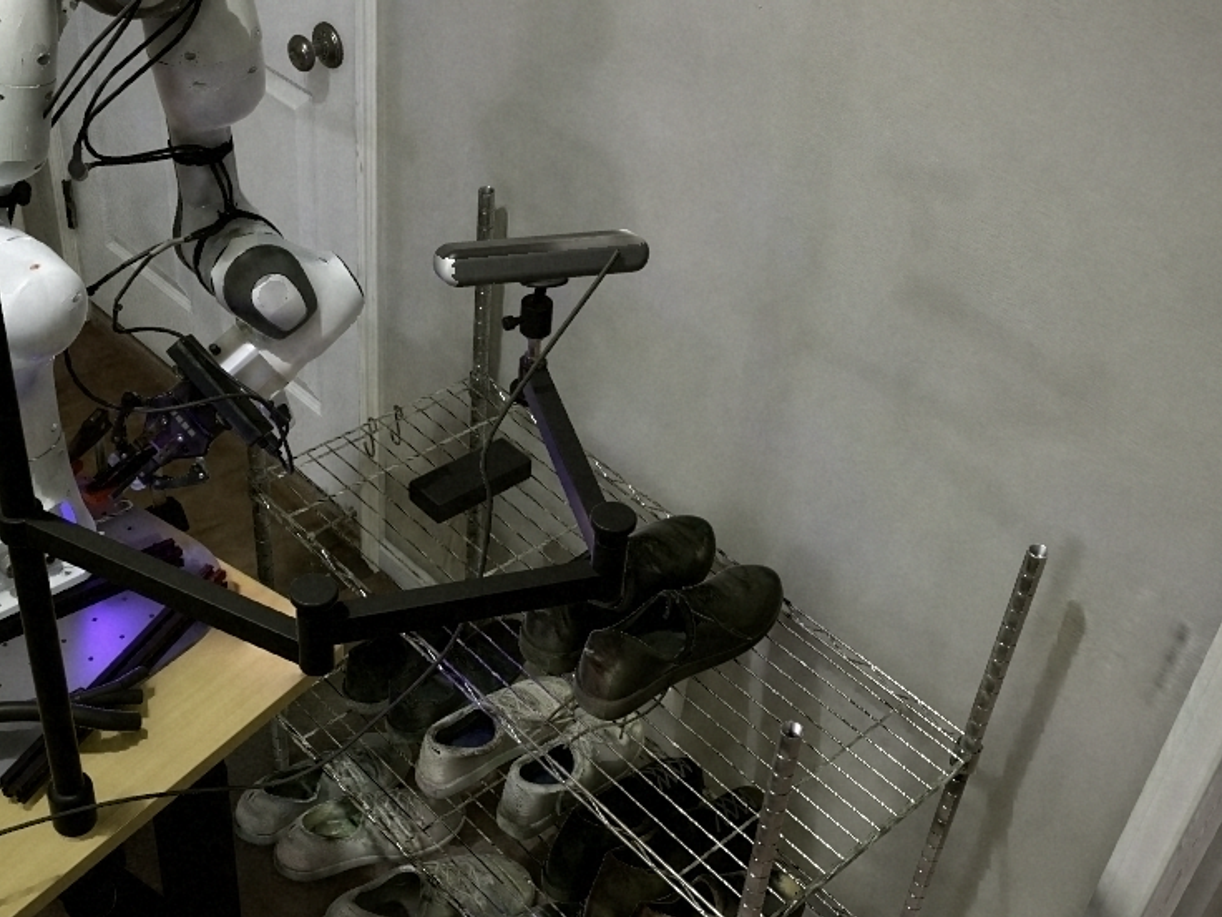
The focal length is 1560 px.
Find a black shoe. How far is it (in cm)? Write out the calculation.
Position in the image: (714, 617)
Endpoints: (640, 608), (682, 680)
Apparent size = √((682 − 640)² + (680 − 608)²) = 83 px
True size ≈ 9.8 cm
Depth = focal length × true size ÷ apparent size = 1560 × 9.8 ÷ 83 = 184.2 cm
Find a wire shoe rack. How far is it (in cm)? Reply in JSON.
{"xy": [757, 874], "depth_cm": 151.0}
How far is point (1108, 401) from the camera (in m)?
1.543
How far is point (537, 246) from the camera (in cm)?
124.3
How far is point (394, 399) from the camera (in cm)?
253.5
